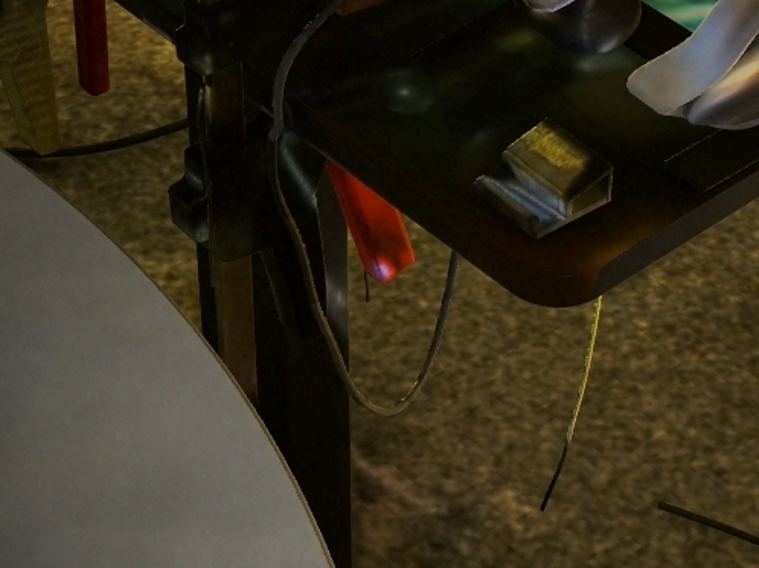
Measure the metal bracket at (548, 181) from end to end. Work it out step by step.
Physical span ≈ 4.5 cm
Endpoints: (507, 149), (587, 213)
Apparent span = √((587 − 507)² + (213 − 149)²) = 102 px
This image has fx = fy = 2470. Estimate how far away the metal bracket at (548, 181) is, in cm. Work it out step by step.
Depth = focal length × physical span ÷ apparent span = 2470 × 4.5 ÷ 102 = 109.0 cm
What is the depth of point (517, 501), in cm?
202.6
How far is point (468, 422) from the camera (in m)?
2.10
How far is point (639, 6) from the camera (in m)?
1.14
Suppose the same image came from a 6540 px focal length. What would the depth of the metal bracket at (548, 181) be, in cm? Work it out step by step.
Depth = focal length × physical span ÷ apparent span = 6540 × 4.5 ÷ 102 = 288.5 cm
